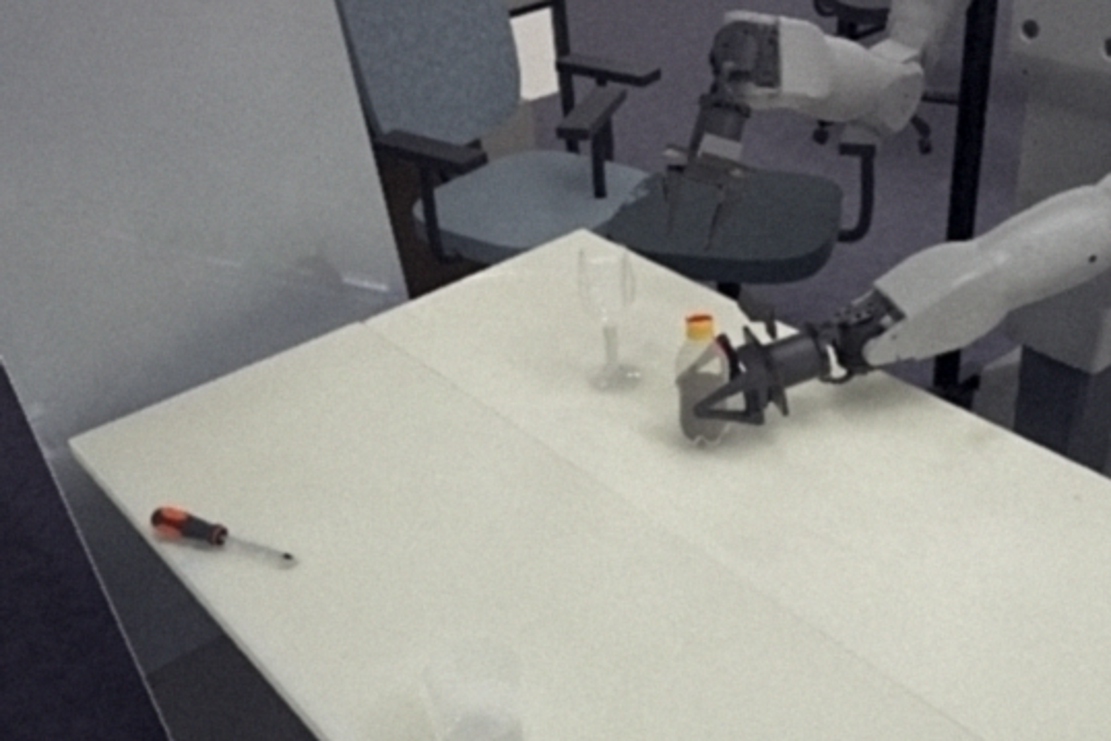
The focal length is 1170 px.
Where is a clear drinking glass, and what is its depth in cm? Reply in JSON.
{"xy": [457, 702], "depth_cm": 98.6}
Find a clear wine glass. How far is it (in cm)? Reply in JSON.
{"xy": [606, 265], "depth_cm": 134.9}
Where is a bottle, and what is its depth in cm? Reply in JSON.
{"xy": [703, 372], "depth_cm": 127.5}
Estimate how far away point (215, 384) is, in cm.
150.7
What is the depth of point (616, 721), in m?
1.006
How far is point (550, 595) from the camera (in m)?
1.142
